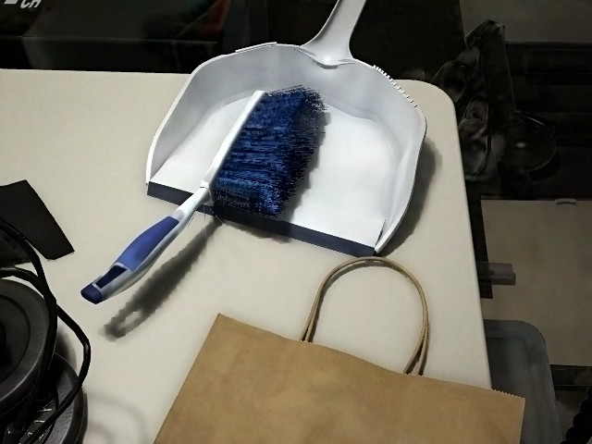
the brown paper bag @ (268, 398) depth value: 21.6in
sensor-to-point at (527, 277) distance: 66.1in
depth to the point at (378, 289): 24.4in
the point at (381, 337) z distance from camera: 23.3in
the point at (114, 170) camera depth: 28.1in
